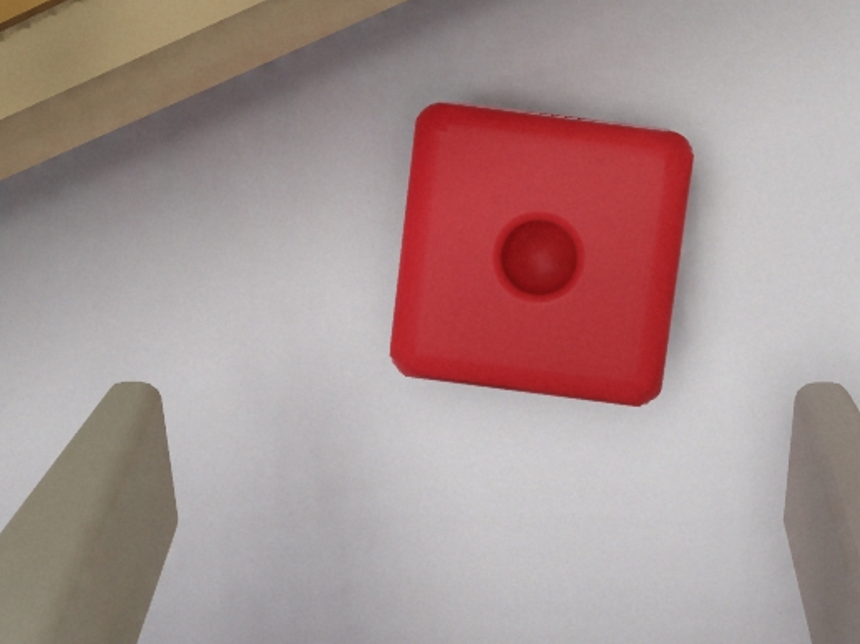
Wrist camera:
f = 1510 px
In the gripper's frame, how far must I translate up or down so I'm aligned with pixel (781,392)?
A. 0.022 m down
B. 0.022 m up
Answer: A.
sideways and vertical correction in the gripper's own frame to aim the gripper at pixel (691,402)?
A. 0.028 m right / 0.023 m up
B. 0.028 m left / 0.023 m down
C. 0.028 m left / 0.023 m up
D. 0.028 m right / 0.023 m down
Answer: D.
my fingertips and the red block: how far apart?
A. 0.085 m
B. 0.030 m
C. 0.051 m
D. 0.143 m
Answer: B.
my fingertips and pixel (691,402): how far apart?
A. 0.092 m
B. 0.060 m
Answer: B.
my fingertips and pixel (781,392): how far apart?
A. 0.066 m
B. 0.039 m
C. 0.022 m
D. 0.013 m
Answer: A.
